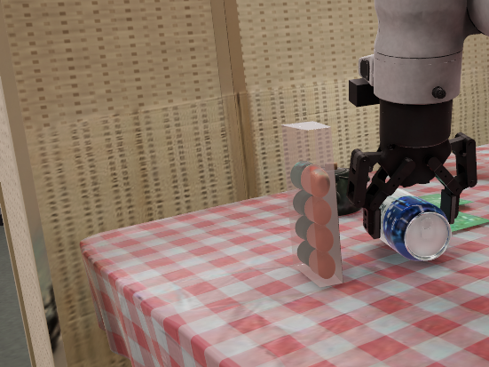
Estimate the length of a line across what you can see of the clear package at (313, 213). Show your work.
Real span: about 17.1 cm
Edges: (306, 121), (319, 287)
Span in pixels = sqrt((319 - 306)^2 + (287 - 121)^2) = 167 px
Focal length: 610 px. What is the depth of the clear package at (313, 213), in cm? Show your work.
Distance from the camera = focal length * real span / span in pixels = 610 * 17.1 / 167 = 62.5 cm
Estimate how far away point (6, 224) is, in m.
1.129
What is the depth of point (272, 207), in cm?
100.1
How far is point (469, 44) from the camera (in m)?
1.814
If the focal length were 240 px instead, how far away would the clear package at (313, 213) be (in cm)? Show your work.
Distance from the camera = focal length * real span / span in pixels = 240 * 17.1 / 167 = 24.6 cm
